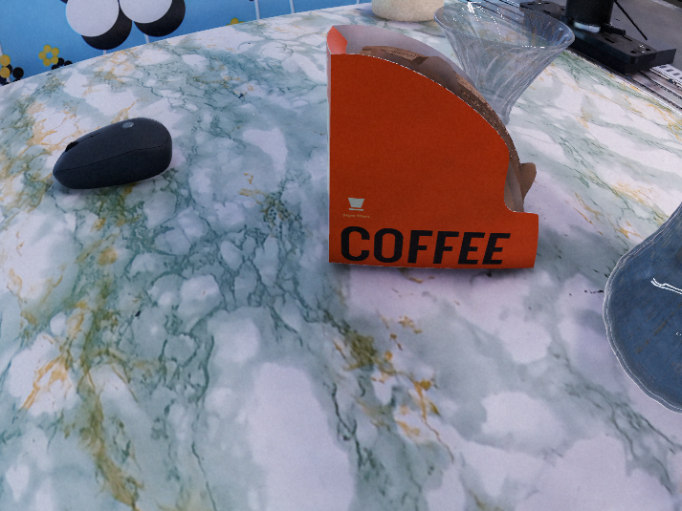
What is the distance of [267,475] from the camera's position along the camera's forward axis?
17.6 cm

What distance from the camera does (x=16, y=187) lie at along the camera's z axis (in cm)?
31.3

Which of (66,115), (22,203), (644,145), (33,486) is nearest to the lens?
(33,486)

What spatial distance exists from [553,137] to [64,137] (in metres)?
0.431

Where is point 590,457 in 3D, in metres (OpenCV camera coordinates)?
(0.107, 0.092, 0.171)

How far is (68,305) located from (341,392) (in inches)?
6.29

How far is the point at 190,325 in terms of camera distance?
22.9cm

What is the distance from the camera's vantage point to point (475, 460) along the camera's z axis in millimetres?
177

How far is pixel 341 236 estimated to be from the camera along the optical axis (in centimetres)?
24.0

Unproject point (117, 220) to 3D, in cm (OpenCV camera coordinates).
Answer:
(-14.9, -2.0, 28.5)

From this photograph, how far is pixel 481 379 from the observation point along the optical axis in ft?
0.670

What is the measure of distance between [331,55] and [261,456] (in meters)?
0.169

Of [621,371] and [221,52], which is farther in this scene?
[221,52]

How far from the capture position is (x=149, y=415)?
0.192 metres

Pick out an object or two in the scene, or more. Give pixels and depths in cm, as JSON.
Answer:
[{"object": "black computer mouse", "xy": [79, 165], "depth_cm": 29.1}, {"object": "clear ribbed dripper", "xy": [504, 31], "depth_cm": 34.1}, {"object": "orange coffee filter box", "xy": [410, 129], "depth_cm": 19.4}]

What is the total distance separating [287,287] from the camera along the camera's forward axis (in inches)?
9.71

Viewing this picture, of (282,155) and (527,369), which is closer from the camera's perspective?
(527,369)

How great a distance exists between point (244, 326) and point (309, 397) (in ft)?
0.170
